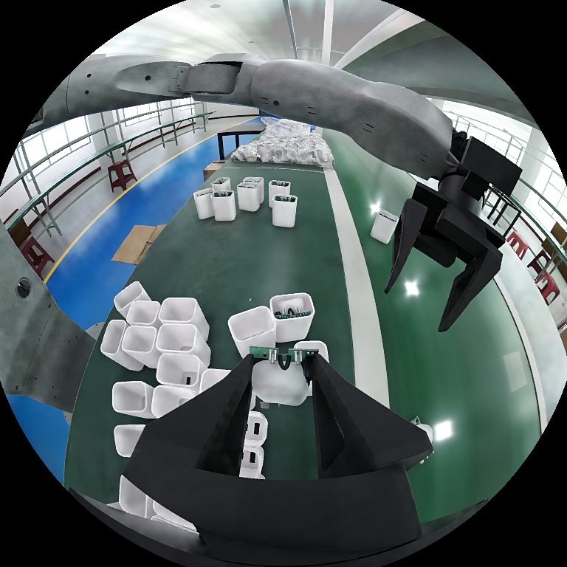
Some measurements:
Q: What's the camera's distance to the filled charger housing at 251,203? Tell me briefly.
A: Somewhere near 0.397 m.
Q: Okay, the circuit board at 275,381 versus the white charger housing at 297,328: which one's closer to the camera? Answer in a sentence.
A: The nearer one is the circuit board.
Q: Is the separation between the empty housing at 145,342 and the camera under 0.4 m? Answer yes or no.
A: Yes.
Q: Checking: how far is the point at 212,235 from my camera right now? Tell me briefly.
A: 0.359 m from the camera.
